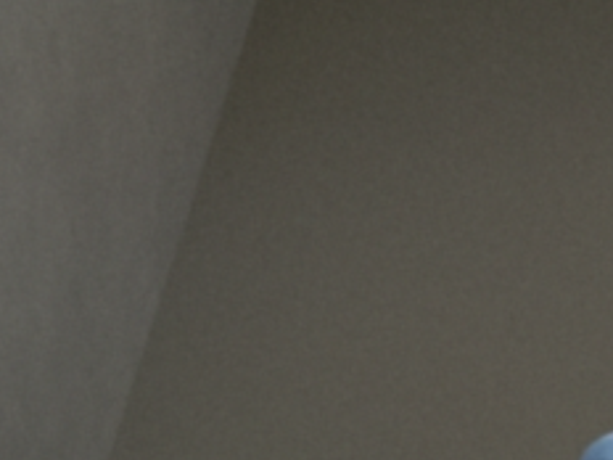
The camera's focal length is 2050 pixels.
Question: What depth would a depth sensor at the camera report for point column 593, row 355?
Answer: about 1.94 m

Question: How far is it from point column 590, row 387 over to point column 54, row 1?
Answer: about 0.61 m

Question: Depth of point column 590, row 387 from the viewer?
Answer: about 1.90 m

